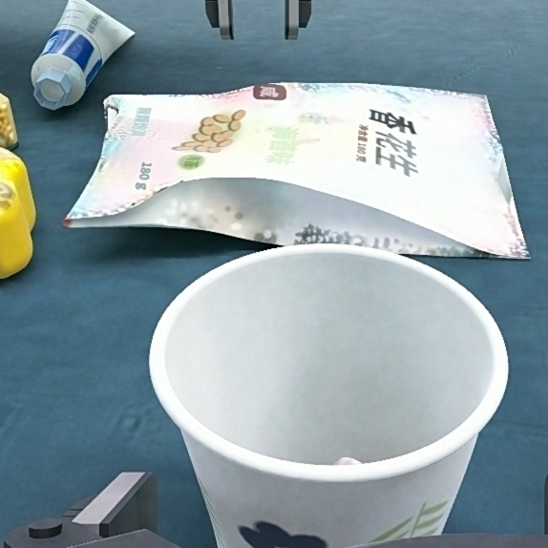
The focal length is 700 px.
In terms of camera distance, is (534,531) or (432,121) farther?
(432,121)

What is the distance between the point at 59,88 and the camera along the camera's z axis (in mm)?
459

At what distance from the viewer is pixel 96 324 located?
0.29 meters

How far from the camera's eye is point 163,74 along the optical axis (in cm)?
54.0

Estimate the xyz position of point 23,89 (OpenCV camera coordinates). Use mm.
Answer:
(-181, -133, 516)

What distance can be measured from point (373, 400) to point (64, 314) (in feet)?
0.50

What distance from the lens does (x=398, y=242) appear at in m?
0.32

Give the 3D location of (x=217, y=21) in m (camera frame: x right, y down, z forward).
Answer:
(-0.030, -0.133, 0.373)

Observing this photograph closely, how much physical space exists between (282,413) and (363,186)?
15.1 cm

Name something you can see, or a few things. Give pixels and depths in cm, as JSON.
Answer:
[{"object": "white snack bag", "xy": [187, 162], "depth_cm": 32.0}, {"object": "white paper cup", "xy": [274, 404], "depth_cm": 19.4}]

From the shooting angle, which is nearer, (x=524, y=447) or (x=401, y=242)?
(x=524, y=447)

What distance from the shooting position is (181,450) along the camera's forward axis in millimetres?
230

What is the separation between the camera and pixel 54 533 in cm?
10.8

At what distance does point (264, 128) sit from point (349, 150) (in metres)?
0.04

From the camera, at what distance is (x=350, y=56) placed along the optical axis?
57.4 cm

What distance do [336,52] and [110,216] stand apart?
344 mm

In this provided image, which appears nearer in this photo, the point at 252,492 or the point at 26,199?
the point at 252,492

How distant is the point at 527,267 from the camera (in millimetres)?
315
